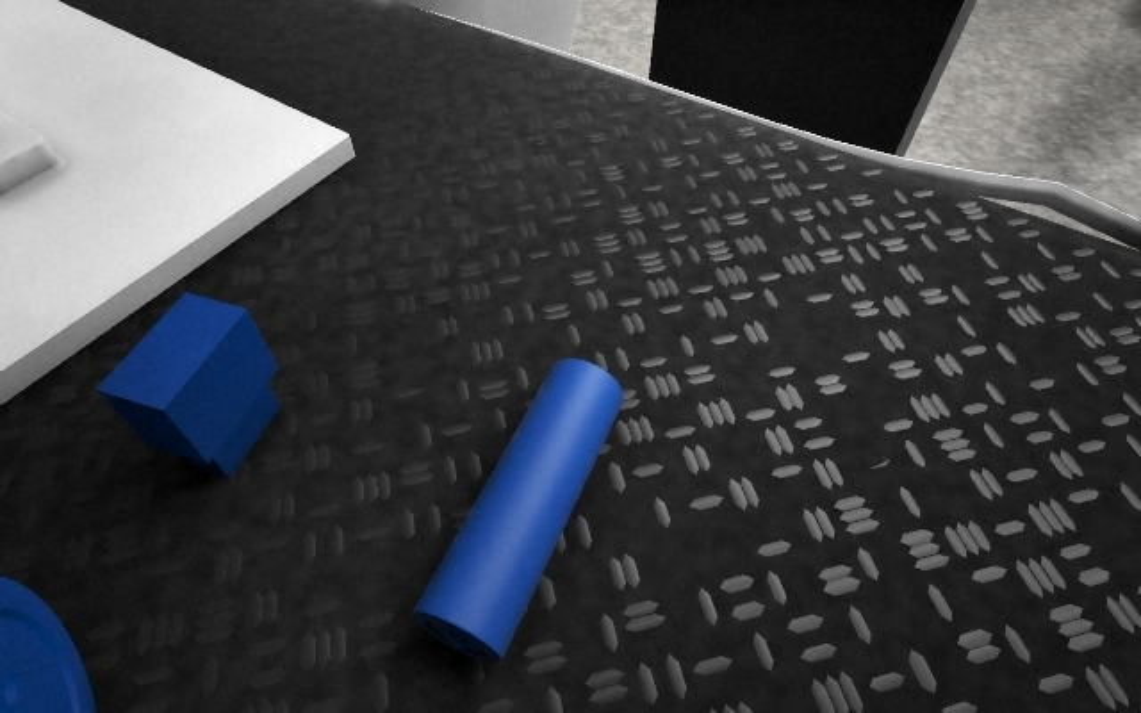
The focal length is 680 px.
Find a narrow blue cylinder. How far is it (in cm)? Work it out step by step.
Pixel: (519, 528)
Edges: (452, 646), (593, 363)
Size in the image = sqrt((593 - 452)^2 + (646 - 363)^2) = 316 px
True size ≈ 5.0 cm
Distance = focal length * true size / size in the image = 680 * 5.0 / 316 = 10.8 cm
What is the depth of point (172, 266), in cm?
14.9
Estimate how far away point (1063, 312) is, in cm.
14.9
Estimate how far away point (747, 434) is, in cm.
12.9
